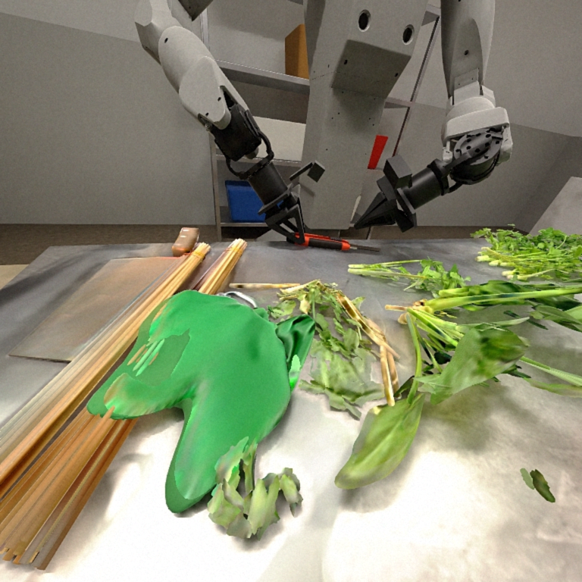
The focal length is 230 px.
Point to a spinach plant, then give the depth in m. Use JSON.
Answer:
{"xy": [499, 356], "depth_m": 0.155}

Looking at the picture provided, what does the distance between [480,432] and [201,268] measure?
1.292 ft

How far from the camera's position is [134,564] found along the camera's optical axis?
0.125 metres

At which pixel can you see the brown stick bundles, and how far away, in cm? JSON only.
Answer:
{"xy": [45, 508], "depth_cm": 11.8}

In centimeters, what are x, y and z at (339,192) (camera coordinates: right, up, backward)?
(16.4, 33.4, -77.9)

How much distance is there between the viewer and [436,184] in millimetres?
395

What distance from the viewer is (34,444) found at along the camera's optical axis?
146mm

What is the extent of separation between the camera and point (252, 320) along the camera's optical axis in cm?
23.3

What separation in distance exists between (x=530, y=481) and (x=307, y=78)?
2.041 meters

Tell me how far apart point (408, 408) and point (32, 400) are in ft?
0.937

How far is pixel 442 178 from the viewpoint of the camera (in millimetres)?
387

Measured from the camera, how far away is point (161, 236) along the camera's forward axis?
193.8 cm

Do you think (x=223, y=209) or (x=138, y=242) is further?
(x=223, y=209)

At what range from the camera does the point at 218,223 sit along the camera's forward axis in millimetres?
1820

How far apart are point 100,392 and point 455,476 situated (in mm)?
274

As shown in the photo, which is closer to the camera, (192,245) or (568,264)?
(192,245)

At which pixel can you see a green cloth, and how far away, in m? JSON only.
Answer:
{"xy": [213, 353], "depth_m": 0.202}

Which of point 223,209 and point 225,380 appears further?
point 223,209

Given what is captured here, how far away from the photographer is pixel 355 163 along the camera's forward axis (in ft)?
2.418

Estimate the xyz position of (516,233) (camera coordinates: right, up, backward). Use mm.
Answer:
(631, 160, -641)
